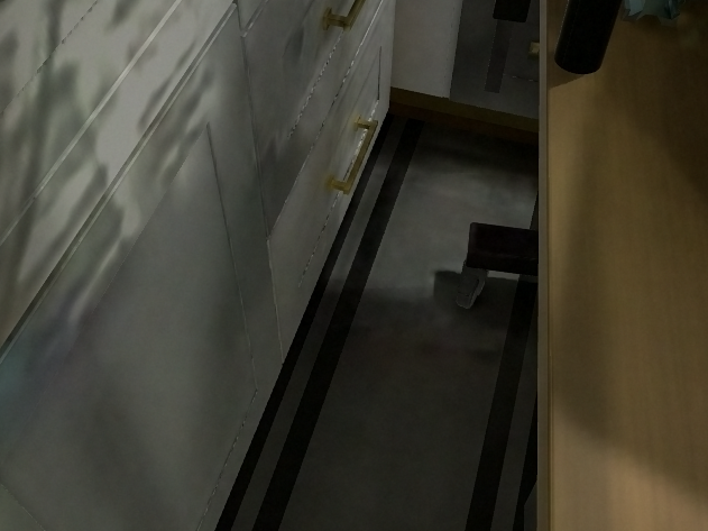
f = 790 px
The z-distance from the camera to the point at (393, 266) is 133 cm.
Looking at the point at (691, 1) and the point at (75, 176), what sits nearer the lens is the point at (75, 176).
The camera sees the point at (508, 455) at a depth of 113 cm.
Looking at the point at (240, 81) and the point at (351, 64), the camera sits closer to the point at (240, 81).
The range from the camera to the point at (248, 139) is 72 cm.
